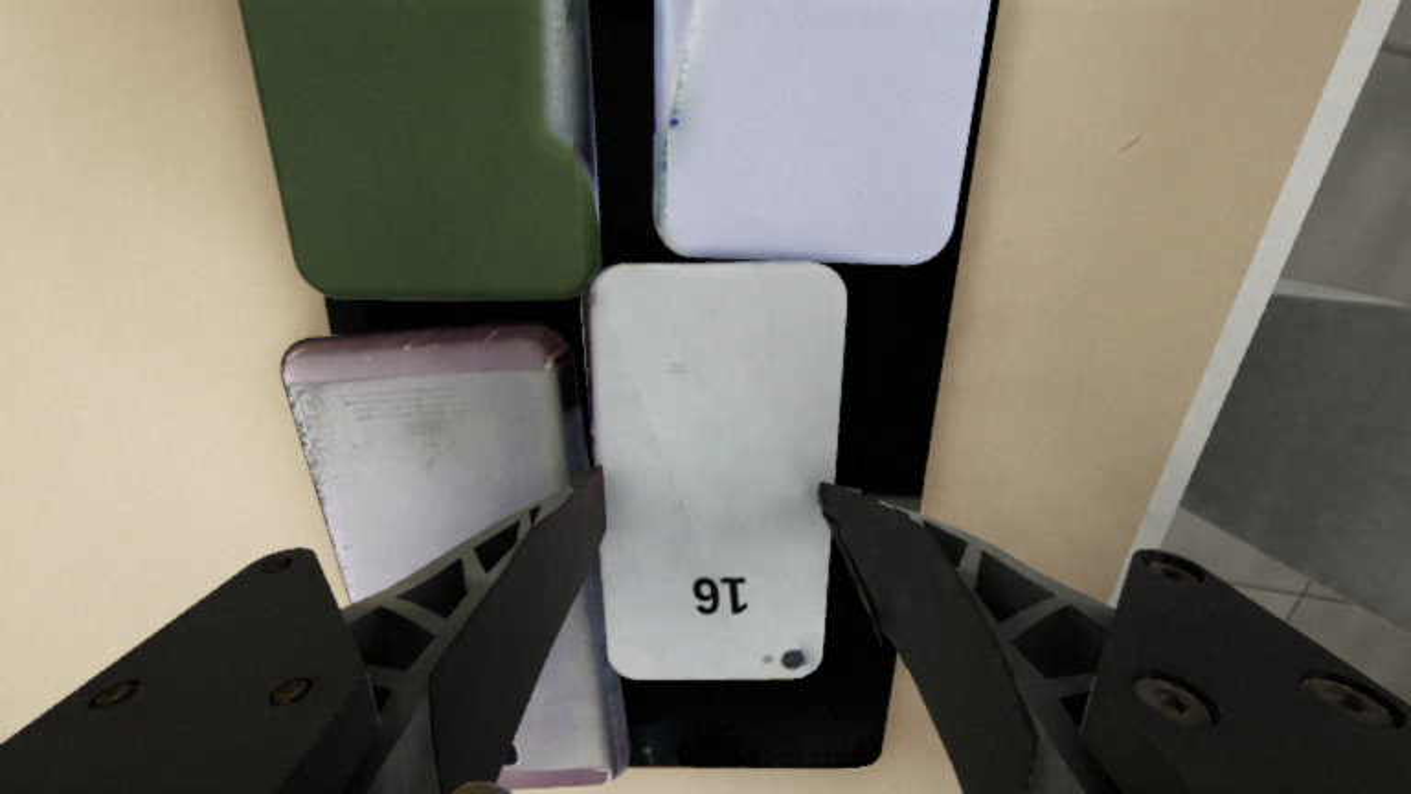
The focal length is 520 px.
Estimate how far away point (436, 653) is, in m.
0.061
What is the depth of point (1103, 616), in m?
0.069
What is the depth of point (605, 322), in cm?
11.6
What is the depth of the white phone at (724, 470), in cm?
12.7
